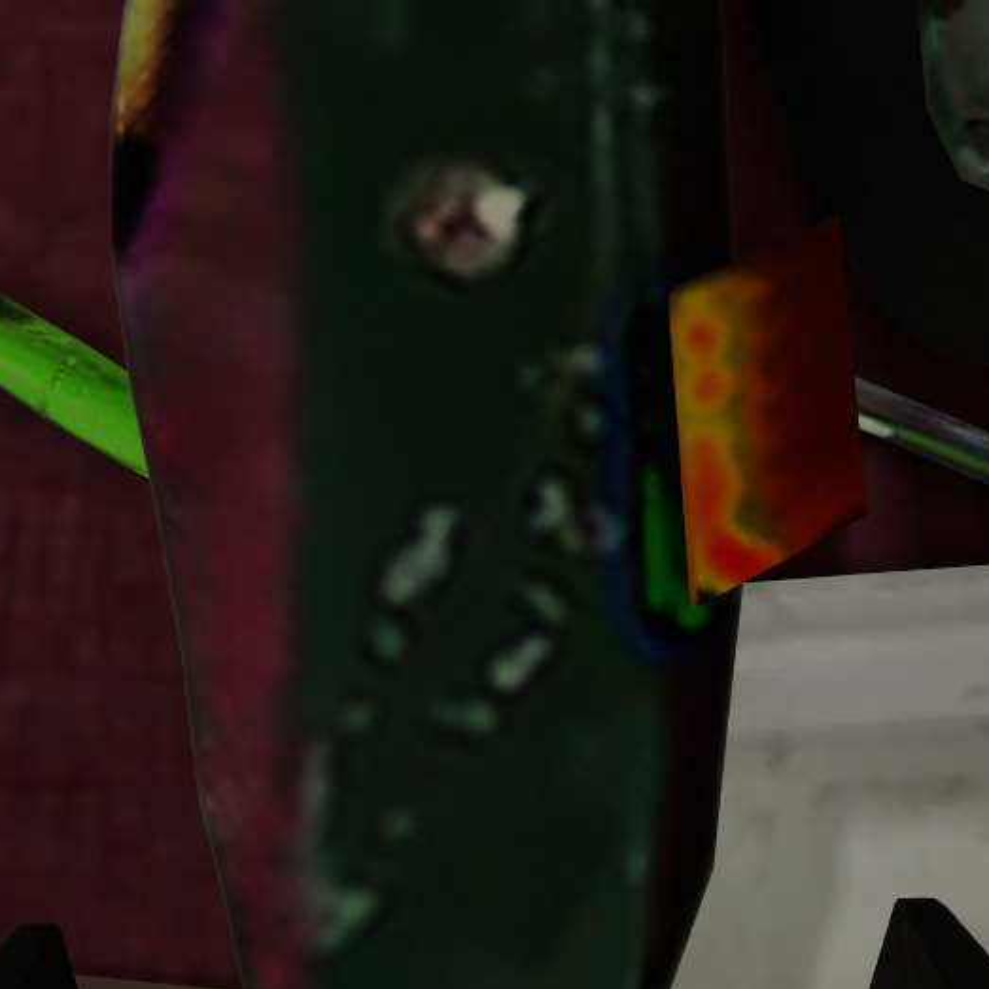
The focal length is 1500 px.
Relative to the jaws, the side-to-side position of the grey-green pen near 938,445 is 77 mm right.
Along where the gripper points, the separation between its tips and the grey-green pen near 938,445 is 134 mm.
The approach depth from the fingertips to the green utility cutter is about 23 mm.
Relative to my fingers, the green pen near 42,371 is on my left.
Measured against the claw, the spot at 876,295 lies right.
